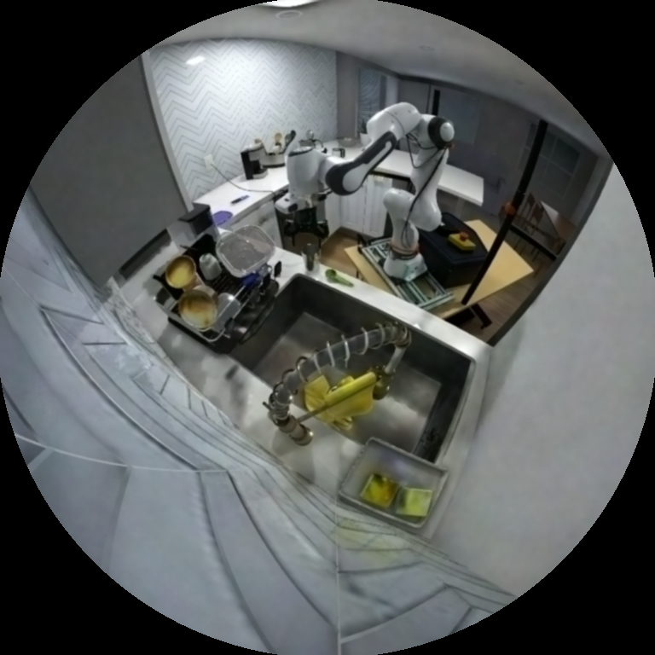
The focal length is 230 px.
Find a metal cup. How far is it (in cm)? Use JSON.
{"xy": [310, 259], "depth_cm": 77.2}
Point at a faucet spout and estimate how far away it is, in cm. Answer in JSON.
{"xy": [401, 344], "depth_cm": 27.9}
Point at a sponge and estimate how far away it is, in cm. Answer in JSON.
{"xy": [420, 498], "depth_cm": 40.4}
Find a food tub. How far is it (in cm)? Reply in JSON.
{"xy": [241, 257], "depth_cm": 62.3}
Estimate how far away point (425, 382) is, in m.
0.843
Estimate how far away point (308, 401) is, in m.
0.805
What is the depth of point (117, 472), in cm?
6.6
